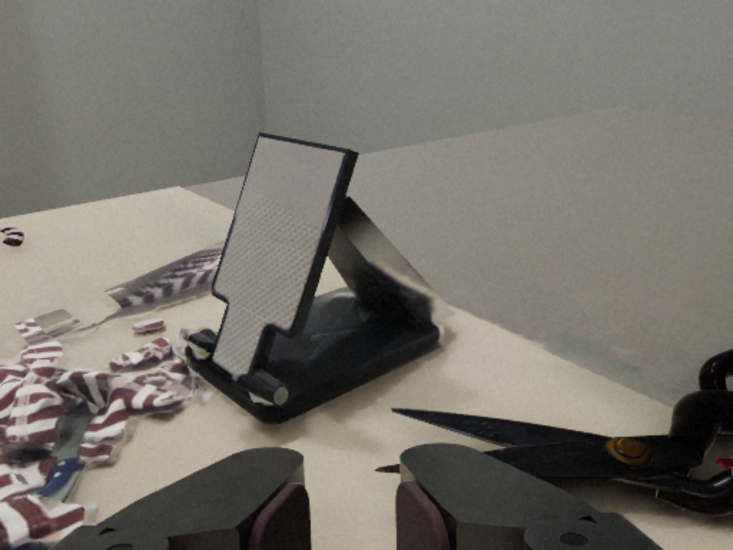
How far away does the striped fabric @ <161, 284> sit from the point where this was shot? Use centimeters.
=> Somewhere near 42.8 centimeters.
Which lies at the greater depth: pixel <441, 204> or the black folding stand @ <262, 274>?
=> Pixel <441, 204>, I'd say.
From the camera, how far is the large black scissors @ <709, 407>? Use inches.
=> Somewhere near 10.5 inches.
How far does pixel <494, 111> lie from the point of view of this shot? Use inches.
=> Approximately 79.1 inches.
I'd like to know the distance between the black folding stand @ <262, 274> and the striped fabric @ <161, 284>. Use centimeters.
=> I get 15.2 centimeters.
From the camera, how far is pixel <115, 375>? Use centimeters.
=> The camera is 29.9 centimeters from pixel <115, 375>.
